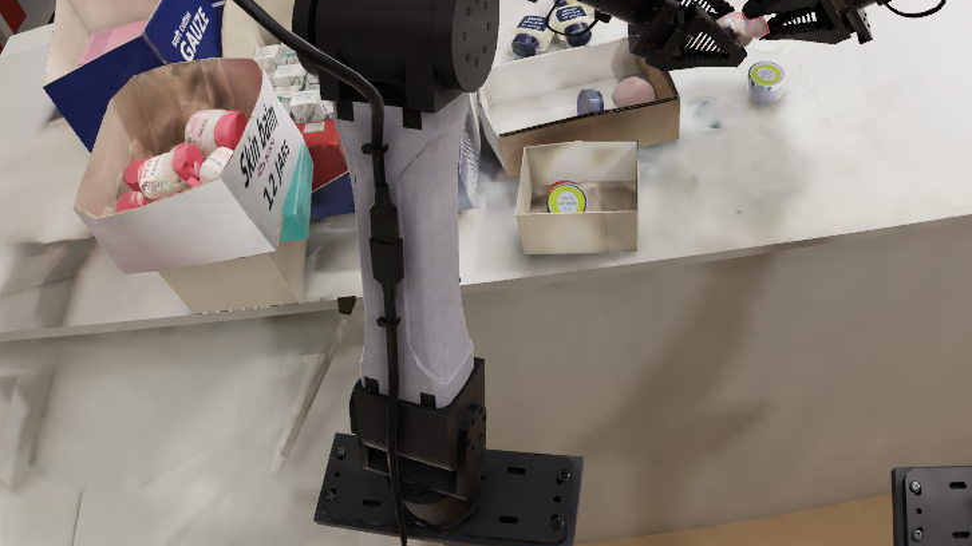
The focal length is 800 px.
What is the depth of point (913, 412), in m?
1.23
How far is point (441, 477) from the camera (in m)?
0.53
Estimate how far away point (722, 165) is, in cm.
76.5
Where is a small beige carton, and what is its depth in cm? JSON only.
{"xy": [591, 167], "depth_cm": 76.2}
